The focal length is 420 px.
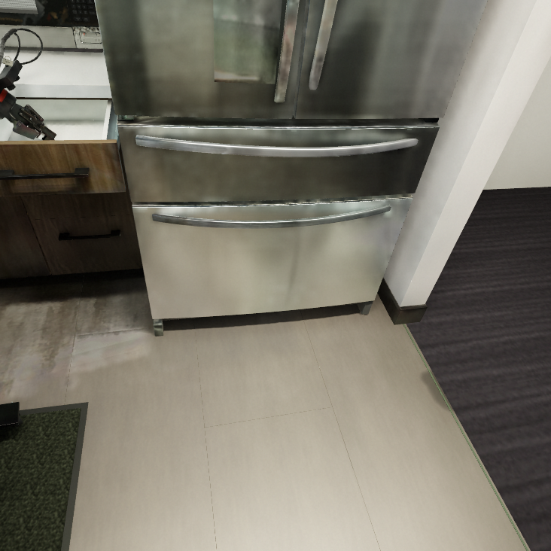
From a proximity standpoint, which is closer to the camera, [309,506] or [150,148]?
[150,148]

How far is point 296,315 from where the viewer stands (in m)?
1.81

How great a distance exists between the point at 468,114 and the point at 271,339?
1.06m

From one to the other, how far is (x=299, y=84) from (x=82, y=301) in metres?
1.26

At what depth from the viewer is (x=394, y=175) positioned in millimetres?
1319

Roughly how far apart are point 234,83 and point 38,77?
2.191ft

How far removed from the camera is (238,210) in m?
1.29

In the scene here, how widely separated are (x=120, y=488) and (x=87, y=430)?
0.758 ft

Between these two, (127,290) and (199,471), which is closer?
(199,471)

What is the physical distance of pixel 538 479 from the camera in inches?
54.60

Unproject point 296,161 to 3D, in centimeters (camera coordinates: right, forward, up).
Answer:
(6.2, 120.8, 33.0)

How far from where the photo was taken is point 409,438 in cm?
145.0

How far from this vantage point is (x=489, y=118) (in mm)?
1202

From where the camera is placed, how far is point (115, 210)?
1.58 m

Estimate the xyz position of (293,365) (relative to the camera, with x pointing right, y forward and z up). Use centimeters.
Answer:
(6.9, 162.2, -35.0)

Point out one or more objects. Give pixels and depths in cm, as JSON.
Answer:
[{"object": "drawer", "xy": [86, 236], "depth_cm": 159.8}]

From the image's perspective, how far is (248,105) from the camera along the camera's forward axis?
1068 mm

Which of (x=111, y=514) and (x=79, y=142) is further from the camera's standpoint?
(x=111, y=514)
